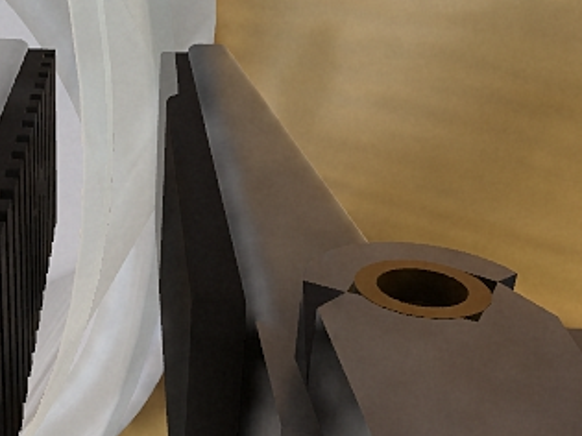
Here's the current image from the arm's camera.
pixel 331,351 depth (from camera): 41 millimeters
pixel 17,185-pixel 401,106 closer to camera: pixel 17,185
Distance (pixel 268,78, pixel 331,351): 266 millimeters
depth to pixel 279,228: 64 millimeters
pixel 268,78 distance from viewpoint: 302 millimeters
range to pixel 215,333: 55 millimeters
